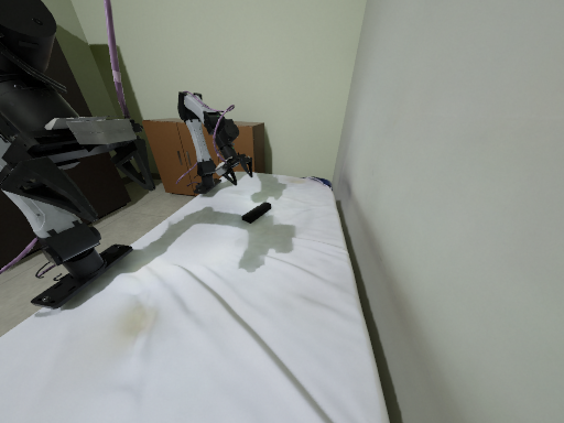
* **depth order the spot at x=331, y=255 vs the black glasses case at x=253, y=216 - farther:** The black glasses case at x=253, y=216.
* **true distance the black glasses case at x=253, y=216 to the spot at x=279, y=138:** 1468 mm.
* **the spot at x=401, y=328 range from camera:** 483 mm.
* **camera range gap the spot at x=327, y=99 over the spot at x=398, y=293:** 1195 mm.
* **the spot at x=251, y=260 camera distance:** 579 mm.
